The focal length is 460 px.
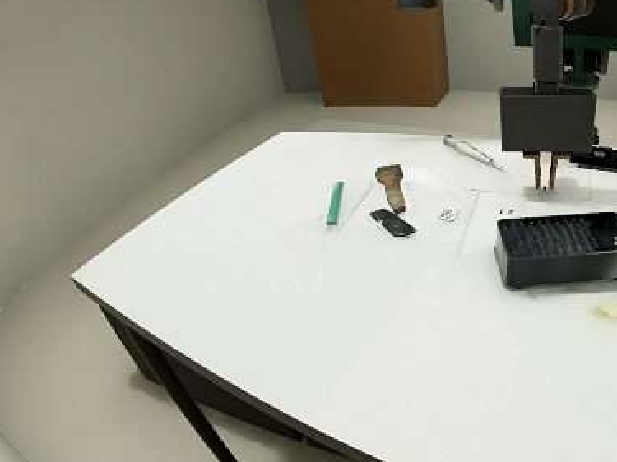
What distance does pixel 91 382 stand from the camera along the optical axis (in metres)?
1.667

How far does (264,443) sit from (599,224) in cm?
114.3

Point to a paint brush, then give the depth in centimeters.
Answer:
(398, 203), 69.5 centimeters

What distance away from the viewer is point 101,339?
1882 mm

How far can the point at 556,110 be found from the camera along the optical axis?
1.848 feet

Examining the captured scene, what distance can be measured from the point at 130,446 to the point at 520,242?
1.416 m

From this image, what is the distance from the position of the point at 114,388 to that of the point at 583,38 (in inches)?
74.10

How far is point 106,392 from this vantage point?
160.6 centimetres

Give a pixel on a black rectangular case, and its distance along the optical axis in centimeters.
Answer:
(553, 245), 49.2 centimeters

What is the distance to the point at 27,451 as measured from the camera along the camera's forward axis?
1410 millimetres

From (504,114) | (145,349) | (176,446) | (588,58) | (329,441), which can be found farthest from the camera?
(176,446)

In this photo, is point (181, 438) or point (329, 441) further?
point (181, 438)

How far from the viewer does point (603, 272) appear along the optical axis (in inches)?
17.95

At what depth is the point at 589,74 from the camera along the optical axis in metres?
0.992

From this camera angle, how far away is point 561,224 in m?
0.521

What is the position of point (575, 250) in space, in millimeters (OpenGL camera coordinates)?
(310, -23, -474)

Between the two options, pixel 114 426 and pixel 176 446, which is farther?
pixel 114 426

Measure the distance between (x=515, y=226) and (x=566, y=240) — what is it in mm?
76

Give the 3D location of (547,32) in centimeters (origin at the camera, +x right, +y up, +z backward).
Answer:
(30.6, 27.0, -51.2)
